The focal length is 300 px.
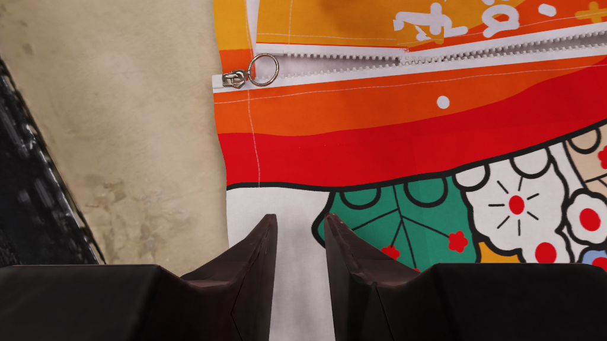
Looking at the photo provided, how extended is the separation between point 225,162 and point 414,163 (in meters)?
0.109

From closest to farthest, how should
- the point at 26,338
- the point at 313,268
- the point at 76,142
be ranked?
the point at 26,338 < the point at 313,268 < the point at 76,142

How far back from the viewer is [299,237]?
17.1 centimetres

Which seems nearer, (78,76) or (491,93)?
(491,93)

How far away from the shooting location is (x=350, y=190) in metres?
0.173

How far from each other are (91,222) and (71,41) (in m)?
0.122

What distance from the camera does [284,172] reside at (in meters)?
0.175

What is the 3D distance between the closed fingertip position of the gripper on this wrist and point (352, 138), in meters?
0.058

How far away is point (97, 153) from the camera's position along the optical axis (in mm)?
194

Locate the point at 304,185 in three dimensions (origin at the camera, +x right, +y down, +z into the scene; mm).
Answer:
(1, 8, 174)

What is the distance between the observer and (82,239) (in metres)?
0.183

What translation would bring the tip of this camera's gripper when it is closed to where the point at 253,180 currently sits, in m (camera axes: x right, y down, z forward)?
(-0.028, -0.012, 0.031)

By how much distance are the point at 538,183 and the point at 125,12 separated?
0.922 ft

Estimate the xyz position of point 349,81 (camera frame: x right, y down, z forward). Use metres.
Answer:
(0.027, -0.053, 0.181)

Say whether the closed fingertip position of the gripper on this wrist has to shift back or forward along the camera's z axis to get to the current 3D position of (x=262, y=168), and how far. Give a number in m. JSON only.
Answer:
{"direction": "forward", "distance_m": 0.032}

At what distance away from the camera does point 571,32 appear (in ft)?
0.603

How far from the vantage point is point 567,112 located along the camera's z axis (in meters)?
0.178

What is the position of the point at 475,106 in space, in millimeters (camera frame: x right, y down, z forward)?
(101, -38, 179)

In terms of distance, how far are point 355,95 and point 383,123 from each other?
0.076 ft

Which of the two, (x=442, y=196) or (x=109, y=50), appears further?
(x=109, y=50)

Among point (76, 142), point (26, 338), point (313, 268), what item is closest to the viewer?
point (26, 338)

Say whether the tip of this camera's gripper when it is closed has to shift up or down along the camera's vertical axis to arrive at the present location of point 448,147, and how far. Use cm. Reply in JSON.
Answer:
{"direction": "up", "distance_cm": 3.1}

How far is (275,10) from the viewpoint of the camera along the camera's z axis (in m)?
0.187

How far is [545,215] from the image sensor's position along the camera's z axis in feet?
0.561

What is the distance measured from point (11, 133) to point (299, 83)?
0.184m

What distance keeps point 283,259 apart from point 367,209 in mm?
55

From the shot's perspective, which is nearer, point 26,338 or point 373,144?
point 26,338
